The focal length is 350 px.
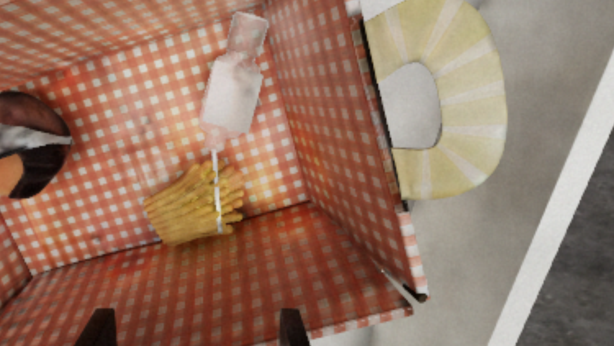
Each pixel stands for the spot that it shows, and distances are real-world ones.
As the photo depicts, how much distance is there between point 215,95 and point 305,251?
10.5 cm

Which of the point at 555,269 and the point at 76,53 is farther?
the point at 555,269

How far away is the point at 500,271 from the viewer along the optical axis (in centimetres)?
20.2

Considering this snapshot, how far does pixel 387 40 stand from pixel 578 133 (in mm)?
96

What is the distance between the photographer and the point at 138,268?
0.708 feet

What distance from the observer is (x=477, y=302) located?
0.212m

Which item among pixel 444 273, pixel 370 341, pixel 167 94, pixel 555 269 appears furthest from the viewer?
pixel 555 269

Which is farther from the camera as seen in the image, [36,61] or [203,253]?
[203,253]

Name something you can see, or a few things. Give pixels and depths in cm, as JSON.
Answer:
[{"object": "yellow toy fries", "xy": [176, 218], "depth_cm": 21.4}, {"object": "small plastic bottle", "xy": [225, 92], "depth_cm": 19.8}]

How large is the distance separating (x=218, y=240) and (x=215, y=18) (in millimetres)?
141

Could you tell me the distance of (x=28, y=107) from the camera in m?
0.168

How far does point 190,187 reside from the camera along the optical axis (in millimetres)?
211

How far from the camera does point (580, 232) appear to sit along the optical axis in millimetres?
1259

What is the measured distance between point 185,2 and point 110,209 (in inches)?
5.89

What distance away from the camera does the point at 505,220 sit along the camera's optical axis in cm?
20.3

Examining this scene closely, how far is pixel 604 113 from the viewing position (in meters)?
0.175

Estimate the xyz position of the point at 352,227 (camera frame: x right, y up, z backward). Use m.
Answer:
(0.021, -0.029, -0.206)

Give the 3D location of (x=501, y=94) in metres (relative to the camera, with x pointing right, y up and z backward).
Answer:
(0.067, 0.030, -0.145)
